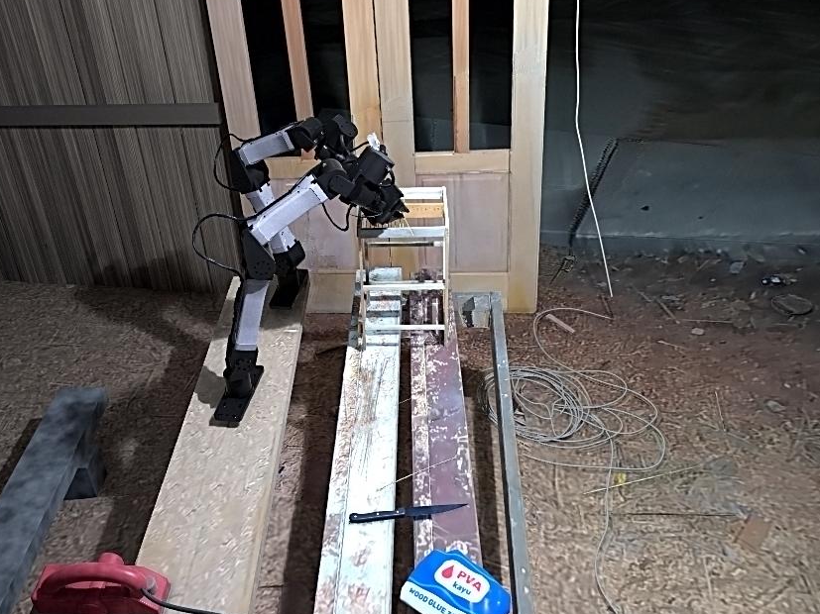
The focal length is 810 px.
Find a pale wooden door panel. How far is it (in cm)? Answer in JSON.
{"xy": [510, 262], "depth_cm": 306.8}
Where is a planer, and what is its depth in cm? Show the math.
Pixel: (91, 581)
Endpoints: (35, 586), (170, 586)
Span in the image = 170 - 35 = 135 px
True span ≈ 24.9 cm
Distance from the camera = focal length · true span / span in the image = 810 · 24.9 / 135 = 149.4 cm
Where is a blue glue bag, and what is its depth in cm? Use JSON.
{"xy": [452, 598], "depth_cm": 142.0}
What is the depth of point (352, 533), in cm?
159.9
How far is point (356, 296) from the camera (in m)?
2.334
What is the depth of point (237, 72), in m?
2.884
